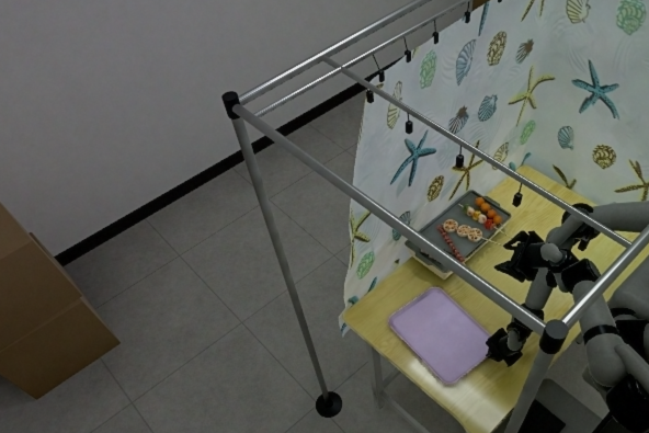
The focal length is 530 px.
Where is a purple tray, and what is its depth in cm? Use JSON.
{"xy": [458, 349], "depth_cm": 165.2}
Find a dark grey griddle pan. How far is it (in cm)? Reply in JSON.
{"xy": [431, 234], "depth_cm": 185.5}
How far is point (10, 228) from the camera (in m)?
2.002
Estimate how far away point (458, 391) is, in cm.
157.7
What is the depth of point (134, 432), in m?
2.299
